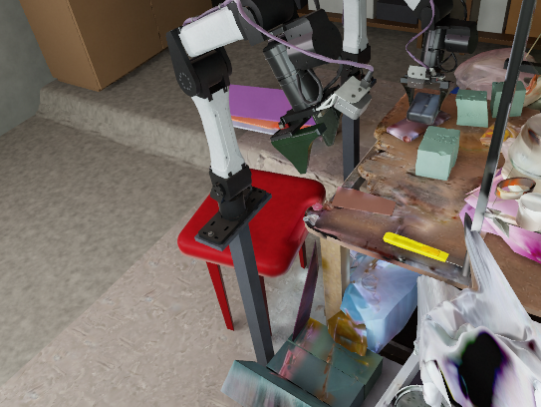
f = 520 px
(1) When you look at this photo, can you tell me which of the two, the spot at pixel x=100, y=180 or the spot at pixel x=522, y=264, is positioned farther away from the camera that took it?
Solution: spot at pixel x=100, y=180
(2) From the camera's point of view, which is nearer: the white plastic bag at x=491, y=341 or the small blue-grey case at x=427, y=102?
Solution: white plastic bag
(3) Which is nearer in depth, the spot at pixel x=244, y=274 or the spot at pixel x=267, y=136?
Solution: spot at pixel x=244, y=274
